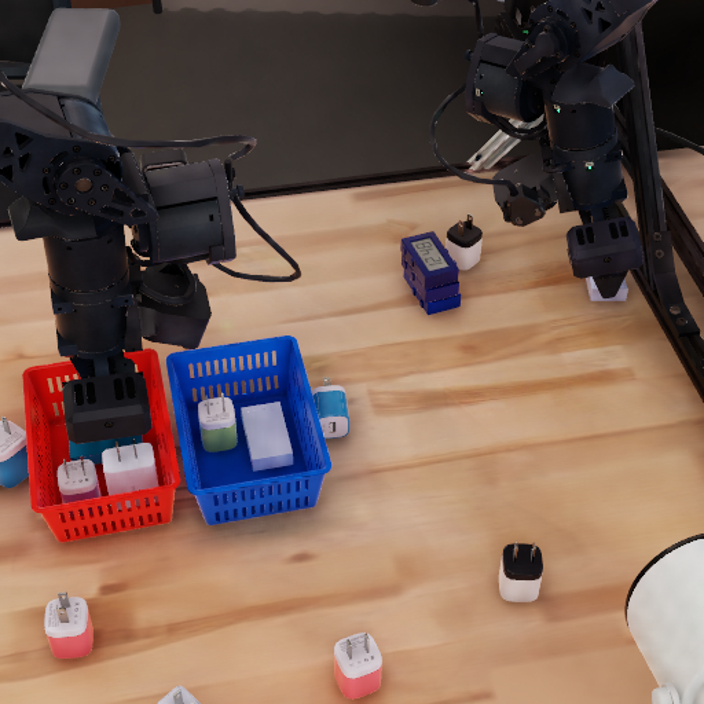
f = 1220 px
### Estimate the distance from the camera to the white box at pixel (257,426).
1.000 m.

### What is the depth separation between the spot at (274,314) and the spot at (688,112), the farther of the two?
1.798 m.

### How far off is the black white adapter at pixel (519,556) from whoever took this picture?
0.889 m.

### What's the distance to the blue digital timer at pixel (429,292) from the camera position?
1.103 m.

